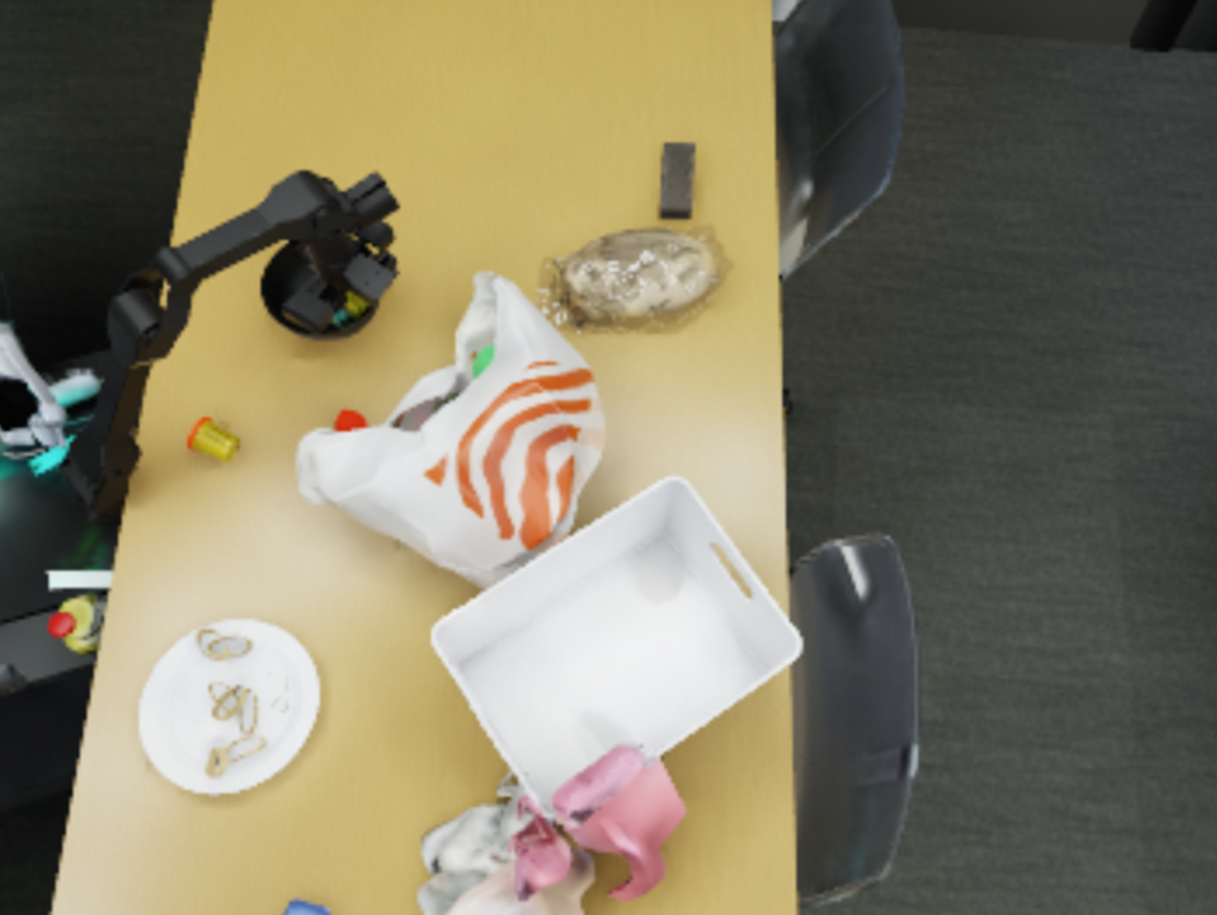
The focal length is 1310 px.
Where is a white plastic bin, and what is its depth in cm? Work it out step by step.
Location: (585, 669)
Edge pixels: (483, 730), (746, 560)
Apparent size = sqrt((746 - 483)**2 + (730 - 560)**2) = 313 px
Real size ~ 41.1 cm
Distance from the camera = focal length * real size / apparent size = 1310 * 41.1 / 313 = 172.0 cm
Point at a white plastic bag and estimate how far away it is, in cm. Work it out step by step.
Location: (498, 467)
Edge pixels: (385, 535), (577, 352)
Apparent size = sqrt((577 - 385)**2 + (535 - 352)**2) = 265 px
Real size ~ 35.9 cm
Distance from the camera = focal length * real size / apparent size = 1310 * 35.9 / 265 = 177.5 cm
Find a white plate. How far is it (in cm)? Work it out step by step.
Location: (182, 711)
Edge pixels: (170, 647), (284, 761)
Apparent size = sqrt((284 - 170)**2 + (761 - 647)**2) = 161 px
Real size ~ 22.0 cm
Distance from the camera = focal length * real size / apparent size = 1310 * 22.0 / 161 = 179.0 cm
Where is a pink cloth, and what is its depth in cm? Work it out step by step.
Location: (645, 808)
Edge pixels: (590, 848), (673, 788)
Apparent size = sqrt((673 - 590)**2 + (848 - 788)**2) = 102 px
Real size ~ 12.2 cm
Distance from the camera = focal length * real size / apparent size = 1310 * 12.2 / 102 = 156.7 cm
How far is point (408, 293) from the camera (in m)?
1.957
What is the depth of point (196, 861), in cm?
163.4
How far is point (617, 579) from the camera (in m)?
1.802
